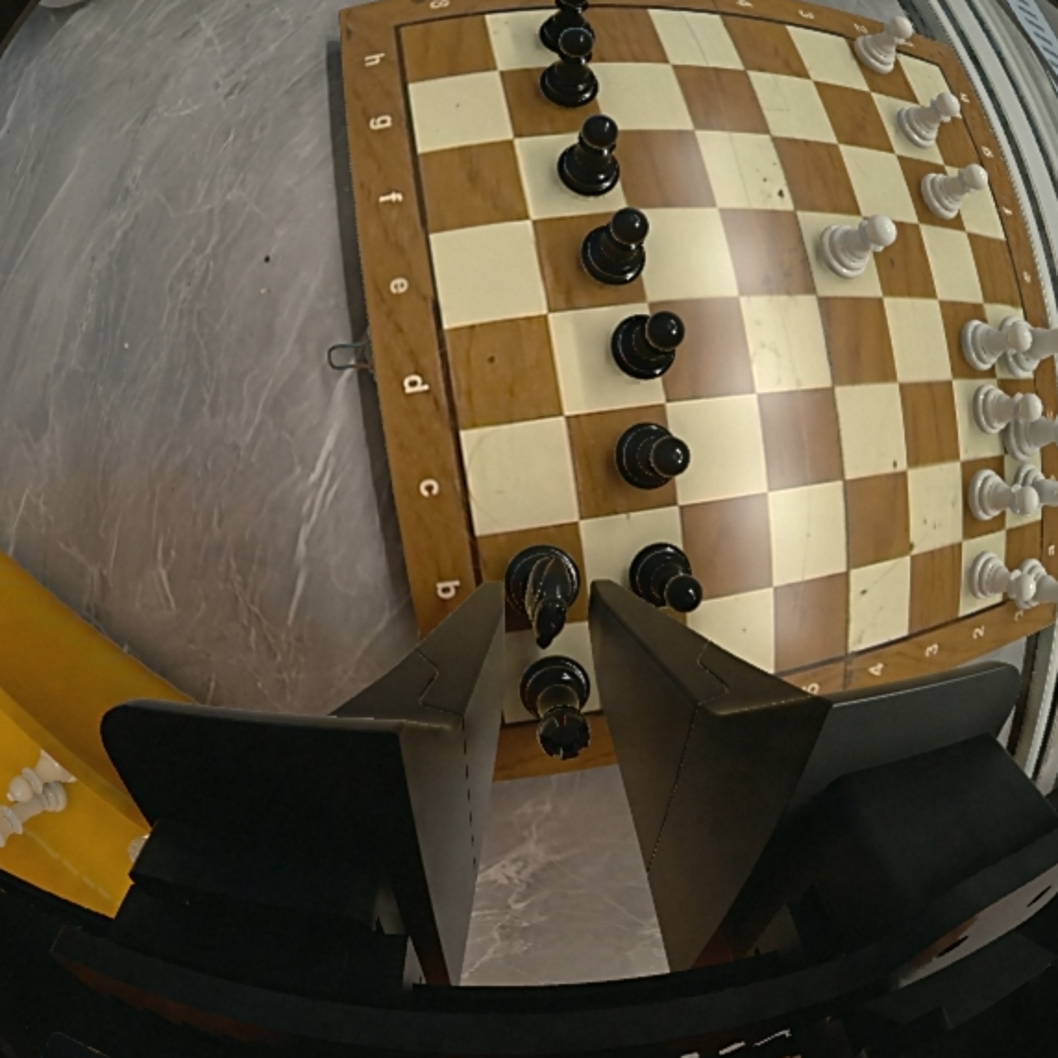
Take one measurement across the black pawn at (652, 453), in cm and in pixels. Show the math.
Physical span ≈ 1.6 cm
Edge pixels: (630, 485), (668, 431)
Span in pixels = √((668 - 630)² + (485 - 431)²) = 66 px
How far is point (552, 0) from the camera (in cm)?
11.1
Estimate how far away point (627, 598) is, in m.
0.09
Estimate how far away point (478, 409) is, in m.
0.13
